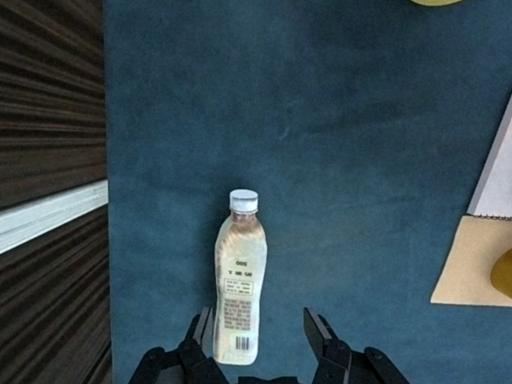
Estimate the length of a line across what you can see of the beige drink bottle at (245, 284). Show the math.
True size ~ 5.0 cm
Endpoints: (216, 284), (261, 285)
Size in pixels = sqrt((261 - 216)**2 + (285 - 284)**2) = 45 px
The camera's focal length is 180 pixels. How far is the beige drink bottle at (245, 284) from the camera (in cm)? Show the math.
Distance = focal length * true size / size in pixels = 180 * 5.0 / 45 = 20.0 cm
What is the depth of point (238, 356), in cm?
22.3
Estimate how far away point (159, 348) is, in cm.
11.0
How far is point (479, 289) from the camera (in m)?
0.258
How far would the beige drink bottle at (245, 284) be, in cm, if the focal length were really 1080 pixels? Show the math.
Distance = focal length * true size / size in pixels = 1080 * 5.0 / 45 = 120.0 cm
